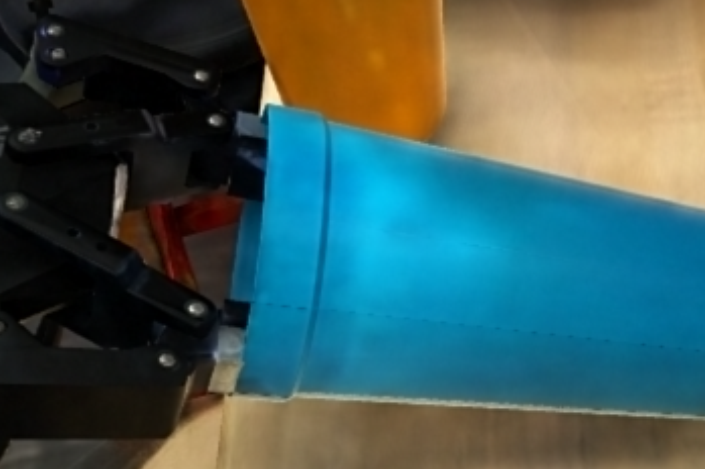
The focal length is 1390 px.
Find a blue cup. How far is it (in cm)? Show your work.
Location: (380, 292)
Edge pixels: (492, 408), (522, 165)
Size in pixels = sqrt((522 - 492)^2 + (408 - 165)^2) = 245 px
True size ≈ 7.1 cm
Distance = focal length * true size / size in pixels = 1390 * 7.1 / 245 = 40.3 cm
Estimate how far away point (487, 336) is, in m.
0.38
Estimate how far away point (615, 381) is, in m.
0.39
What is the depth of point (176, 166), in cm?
41.9
